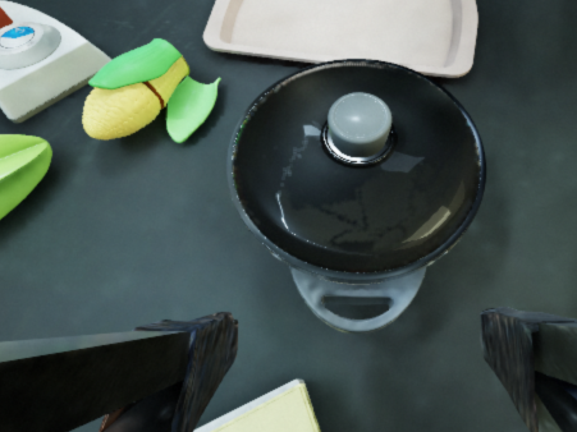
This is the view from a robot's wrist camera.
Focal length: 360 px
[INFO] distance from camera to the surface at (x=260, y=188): 155 mm
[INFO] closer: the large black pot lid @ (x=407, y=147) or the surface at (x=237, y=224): the large black pot lid @ (x=407, y=147)
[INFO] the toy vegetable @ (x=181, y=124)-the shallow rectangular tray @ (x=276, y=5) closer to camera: the toy vegetable
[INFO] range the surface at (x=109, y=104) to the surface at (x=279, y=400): 191 mm
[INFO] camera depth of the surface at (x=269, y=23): 297 mm
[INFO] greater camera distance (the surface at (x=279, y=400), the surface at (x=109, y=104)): the surface at (x=109, y=104)
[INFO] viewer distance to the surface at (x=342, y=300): 164 mm
